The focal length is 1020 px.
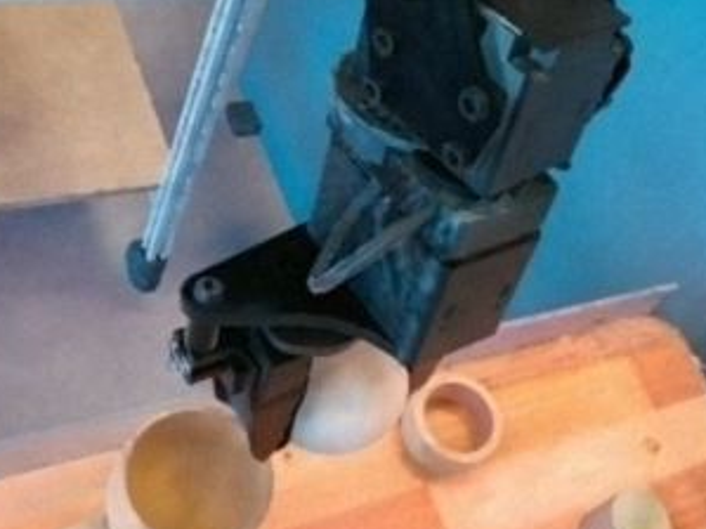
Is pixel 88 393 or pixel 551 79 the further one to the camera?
pixel 88 393

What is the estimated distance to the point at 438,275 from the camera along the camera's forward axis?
0.207 meters

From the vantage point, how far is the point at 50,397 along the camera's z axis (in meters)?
0.954

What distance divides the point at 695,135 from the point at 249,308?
0.419 metres

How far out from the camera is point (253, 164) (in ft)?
3.839

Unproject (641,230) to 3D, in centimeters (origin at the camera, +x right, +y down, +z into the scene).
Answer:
(17.9, -2.1, 62.0)

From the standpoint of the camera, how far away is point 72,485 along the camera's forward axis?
377 mm

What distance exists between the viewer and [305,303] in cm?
23.0

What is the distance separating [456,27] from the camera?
6.92 inches

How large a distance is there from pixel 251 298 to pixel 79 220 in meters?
0.872

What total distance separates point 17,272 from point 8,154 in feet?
0.569

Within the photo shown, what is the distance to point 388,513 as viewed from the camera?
41.1 centimetres

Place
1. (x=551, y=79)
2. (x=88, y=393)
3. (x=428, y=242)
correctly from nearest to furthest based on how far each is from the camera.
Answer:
(x=551, y=79) < (x=428, y=242) < (x=88, y=393)

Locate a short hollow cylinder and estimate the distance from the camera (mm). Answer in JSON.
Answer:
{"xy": [489, 428], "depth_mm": 432}

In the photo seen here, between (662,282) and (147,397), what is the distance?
0.548 m

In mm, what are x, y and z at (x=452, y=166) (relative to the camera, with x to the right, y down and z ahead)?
(18, -18, 186)

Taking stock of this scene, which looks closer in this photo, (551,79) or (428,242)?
(551,79)

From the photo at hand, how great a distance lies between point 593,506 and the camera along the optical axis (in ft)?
1.455
